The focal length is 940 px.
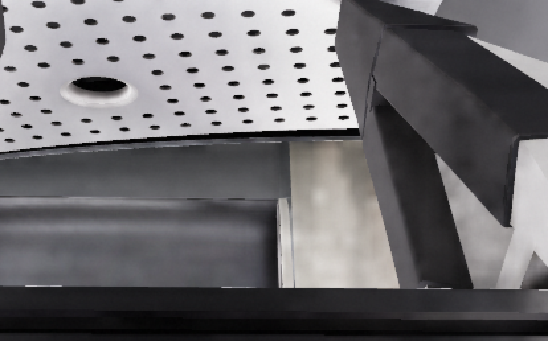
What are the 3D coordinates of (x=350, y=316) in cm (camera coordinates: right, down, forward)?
(0.7, 1.4, 9.2)

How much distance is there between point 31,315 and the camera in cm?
8.9

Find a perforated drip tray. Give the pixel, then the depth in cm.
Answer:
(313,16), 21.6 cm

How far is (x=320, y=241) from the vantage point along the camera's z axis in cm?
34.6

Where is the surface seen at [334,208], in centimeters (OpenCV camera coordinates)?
(2.2, 1.4, 35.3)

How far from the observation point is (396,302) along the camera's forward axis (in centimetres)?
9.3

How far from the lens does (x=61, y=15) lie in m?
0.210

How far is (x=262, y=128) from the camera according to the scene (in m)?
0.277

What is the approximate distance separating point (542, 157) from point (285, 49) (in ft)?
0.457

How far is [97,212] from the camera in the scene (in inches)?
13.82

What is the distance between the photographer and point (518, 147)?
99mm

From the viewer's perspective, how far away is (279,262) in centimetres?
34.5

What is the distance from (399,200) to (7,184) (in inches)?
9.14
